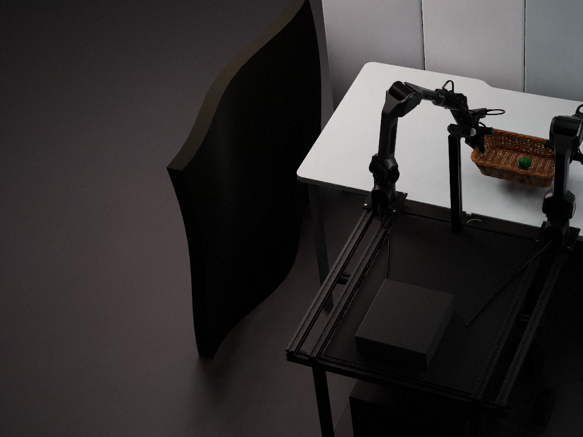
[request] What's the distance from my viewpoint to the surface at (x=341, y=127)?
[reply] roughly 5.09 m
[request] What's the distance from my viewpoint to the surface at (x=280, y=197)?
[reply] roughly 5.51 m
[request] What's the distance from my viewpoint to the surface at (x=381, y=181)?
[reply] roughly 4.62 m
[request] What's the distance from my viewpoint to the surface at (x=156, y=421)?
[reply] roughly 5.13 m
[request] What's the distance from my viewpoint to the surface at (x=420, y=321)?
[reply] roughly 4.23 m
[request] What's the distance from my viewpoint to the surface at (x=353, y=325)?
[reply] roughly 4.34 m
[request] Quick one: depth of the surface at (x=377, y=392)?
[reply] roughly 4.43 m
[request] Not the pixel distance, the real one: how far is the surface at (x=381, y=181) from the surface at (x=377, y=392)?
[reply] roughly 0.71 m
